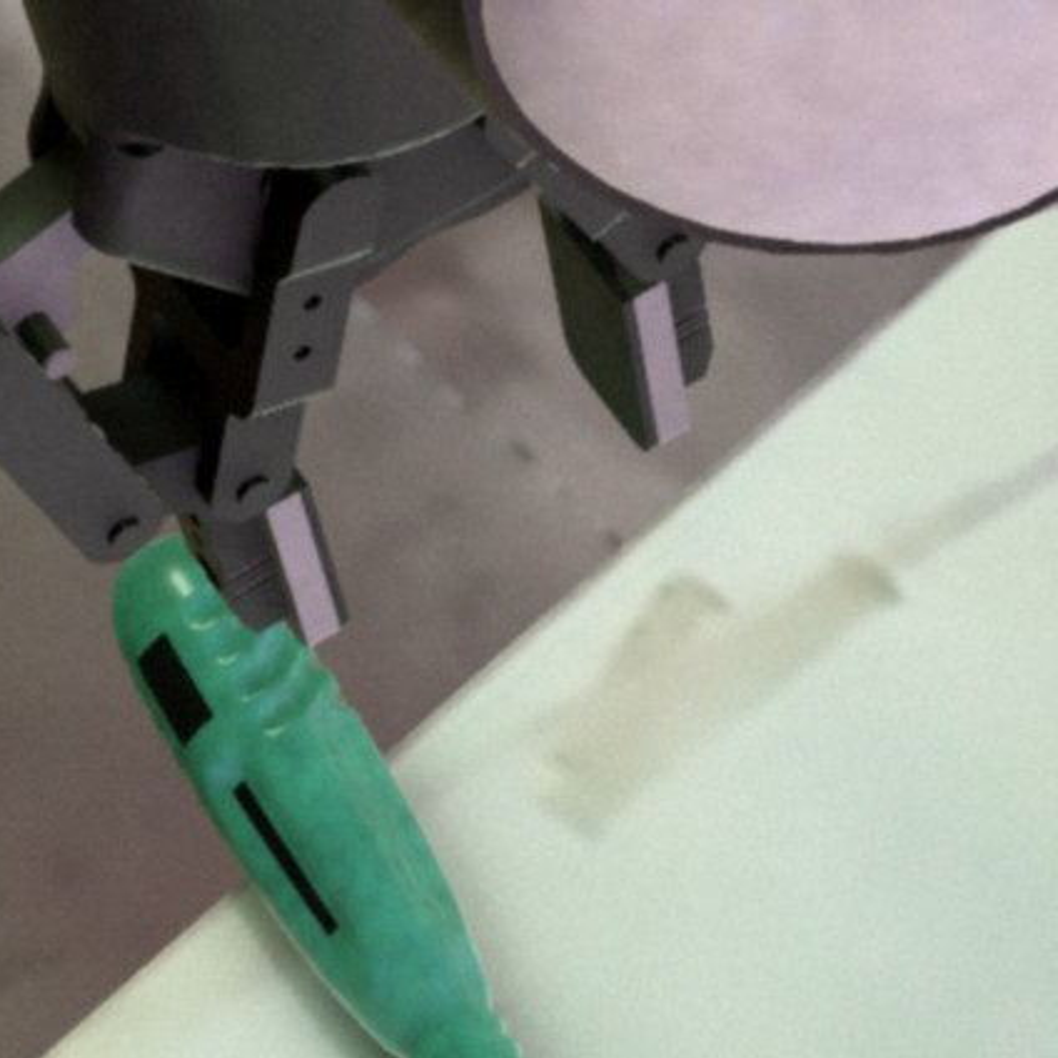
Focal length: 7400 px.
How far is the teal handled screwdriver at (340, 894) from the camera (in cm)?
108.8
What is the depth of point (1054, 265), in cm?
114.3
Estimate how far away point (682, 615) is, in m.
1.125
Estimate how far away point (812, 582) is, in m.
1.125
